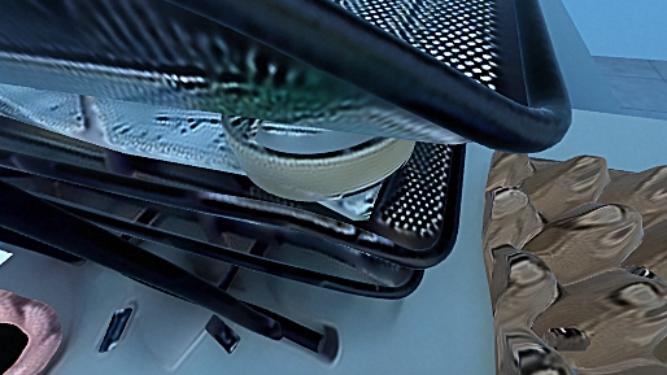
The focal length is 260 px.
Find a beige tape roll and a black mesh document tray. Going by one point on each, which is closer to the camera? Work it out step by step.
Beige tape roll: pixel (338, 181), depth ≈ 9.5 cm
Black mesh document tray: pixel (428, 66), depth ≈ 2.8 cm
Depths: 2.8 < 9.5
Answer: black mesh document tray
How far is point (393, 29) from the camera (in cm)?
8.4
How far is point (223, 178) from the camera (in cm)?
12.7
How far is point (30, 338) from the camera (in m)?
0.16
